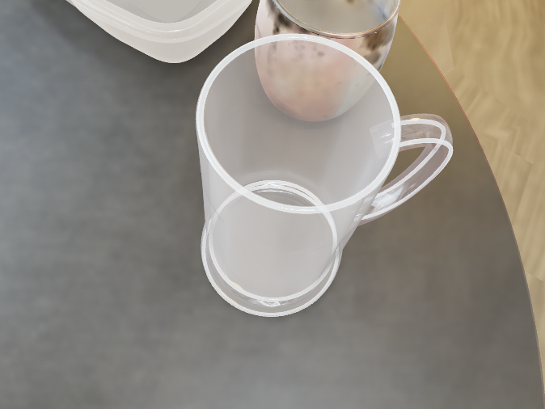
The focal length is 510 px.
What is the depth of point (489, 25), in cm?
153.5
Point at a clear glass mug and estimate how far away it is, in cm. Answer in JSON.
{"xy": [282, 133], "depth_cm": 29.9}
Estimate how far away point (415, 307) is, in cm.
34.9
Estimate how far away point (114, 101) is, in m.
0.40
